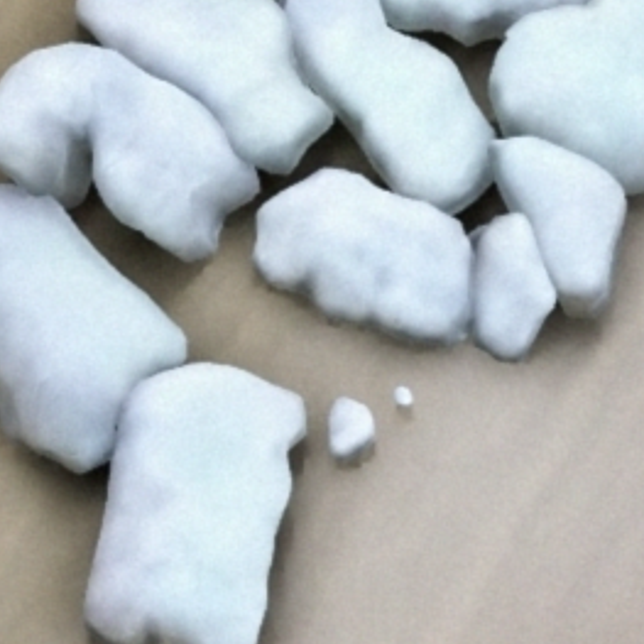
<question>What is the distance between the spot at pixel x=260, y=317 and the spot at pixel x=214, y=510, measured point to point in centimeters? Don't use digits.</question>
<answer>Three centimetres</answer>
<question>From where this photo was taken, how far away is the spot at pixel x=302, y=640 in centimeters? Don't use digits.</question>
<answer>Thirty centimetres</answer>
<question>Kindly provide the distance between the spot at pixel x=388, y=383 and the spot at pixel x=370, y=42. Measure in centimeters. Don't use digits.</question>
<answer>Four centimetres</answer>
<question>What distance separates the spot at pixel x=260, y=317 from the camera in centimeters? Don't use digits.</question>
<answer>Thirty-two centimetres</answer>
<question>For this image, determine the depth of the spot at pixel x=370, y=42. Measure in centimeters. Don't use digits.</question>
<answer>Thirty-three centimetres</answer>
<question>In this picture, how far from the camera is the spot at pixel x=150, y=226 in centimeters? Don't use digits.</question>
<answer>Thirty-two centimetres</answer>
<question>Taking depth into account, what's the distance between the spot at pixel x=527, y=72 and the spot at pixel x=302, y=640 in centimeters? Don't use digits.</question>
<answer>Six centimetres</answer>
